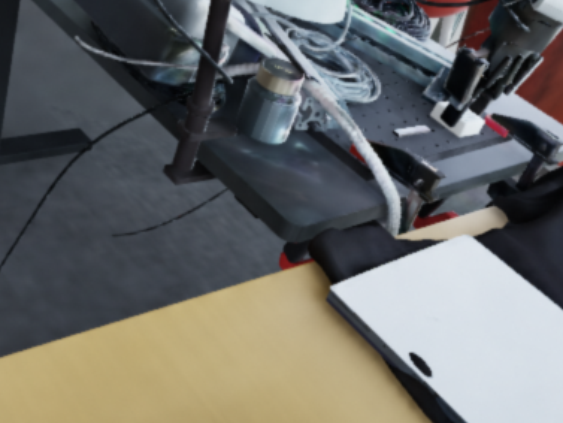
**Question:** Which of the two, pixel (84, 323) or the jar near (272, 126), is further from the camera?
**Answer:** pixel (84, 323)

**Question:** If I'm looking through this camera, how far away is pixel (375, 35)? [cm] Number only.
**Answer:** 106.6

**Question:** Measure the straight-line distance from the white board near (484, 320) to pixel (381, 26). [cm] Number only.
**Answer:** 55.4

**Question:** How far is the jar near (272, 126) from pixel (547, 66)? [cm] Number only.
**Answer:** 126.1

